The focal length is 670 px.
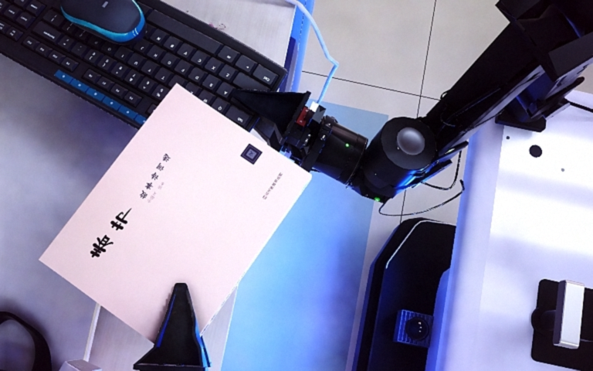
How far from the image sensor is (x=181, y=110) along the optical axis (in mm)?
647

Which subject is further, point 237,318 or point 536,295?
point 237,318

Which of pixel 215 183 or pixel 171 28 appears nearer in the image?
pixel 215 183

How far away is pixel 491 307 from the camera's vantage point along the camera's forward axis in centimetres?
89.1

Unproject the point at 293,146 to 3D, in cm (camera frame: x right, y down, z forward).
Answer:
(-0.4, -4.3, 73.7)

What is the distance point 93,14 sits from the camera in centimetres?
73.6

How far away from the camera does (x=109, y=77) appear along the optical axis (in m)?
0.75

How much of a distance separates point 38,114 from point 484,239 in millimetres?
616

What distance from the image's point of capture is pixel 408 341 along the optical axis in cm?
143.3

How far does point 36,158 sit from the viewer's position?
0.84 meters

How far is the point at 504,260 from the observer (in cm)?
90.8

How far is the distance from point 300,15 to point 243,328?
2.436ft

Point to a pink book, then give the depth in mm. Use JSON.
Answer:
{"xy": [141, 243], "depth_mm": 616}

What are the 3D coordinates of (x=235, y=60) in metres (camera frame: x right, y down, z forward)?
(-0.069, -0.141, 0.752)

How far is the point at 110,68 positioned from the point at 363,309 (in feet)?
3.26

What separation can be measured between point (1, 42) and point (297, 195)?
412 millimetres

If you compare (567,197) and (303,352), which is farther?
(303,352)

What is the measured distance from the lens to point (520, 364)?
2.872ft
